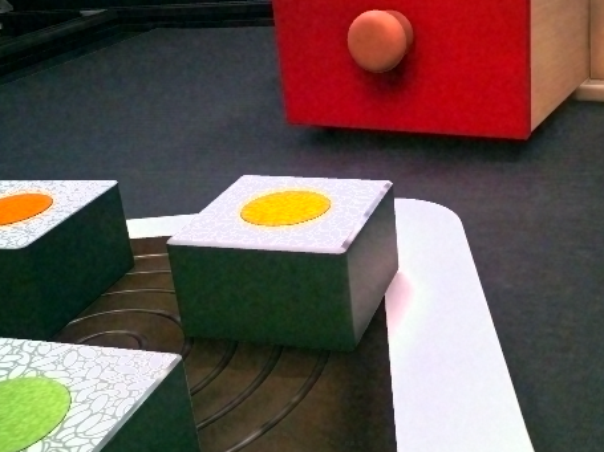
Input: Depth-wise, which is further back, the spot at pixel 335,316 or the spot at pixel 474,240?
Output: the spot at pixel 474,240
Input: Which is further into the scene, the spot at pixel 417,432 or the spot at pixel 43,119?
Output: the spot at pixel 43,119
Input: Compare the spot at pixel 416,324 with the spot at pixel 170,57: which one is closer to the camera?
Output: the spot at pixel 416,324
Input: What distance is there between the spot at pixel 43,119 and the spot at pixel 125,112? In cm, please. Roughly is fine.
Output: 5 centimetres
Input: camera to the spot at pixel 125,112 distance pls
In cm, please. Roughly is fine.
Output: 48 centimetres
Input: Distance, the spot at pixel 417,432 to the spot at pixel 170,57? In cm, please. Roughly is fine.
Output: 52 centimetres
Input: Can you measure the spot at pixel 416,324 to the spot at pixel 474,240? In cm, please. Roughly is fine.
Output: 11 centimetres
